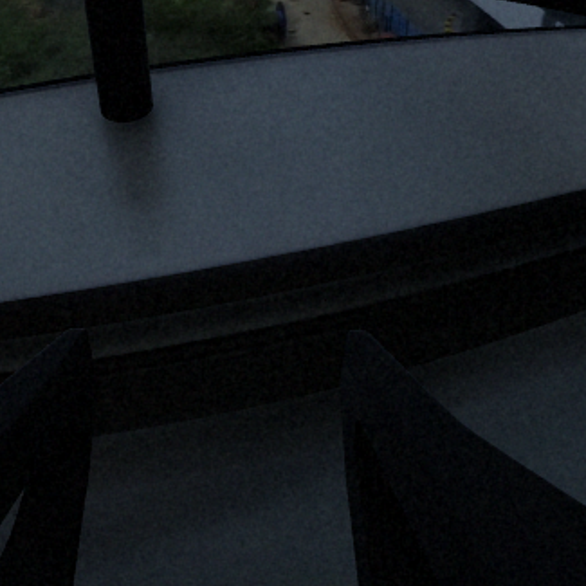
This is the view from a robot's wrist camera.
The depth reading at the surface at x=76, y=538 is 0.09m.
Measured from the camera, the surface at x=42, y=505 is 0.08m away.
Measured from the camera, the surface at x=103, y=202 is 0.21m away.
